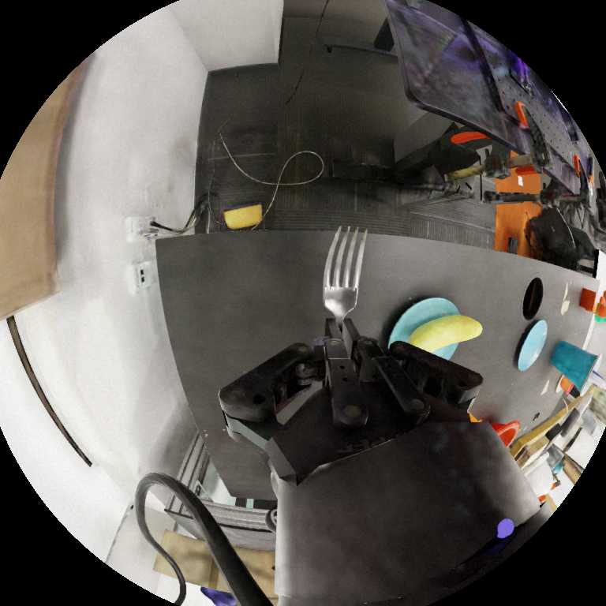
gripper translation to the yellow banana at 428,337 ... Right 9.7 cm, down 1.9 cm, forward 1.6 cm
jaw alignment to the bar clamp at 492,167 ... Right 27.6 cm, up 20.7 cm
jaw alignment to the light blue plate at 529,346 ... Right 37.6 cm, down 7.7 cm
jaw tips to the light blue plate at 529,346 forward along the approach axis ... 4.6 cm
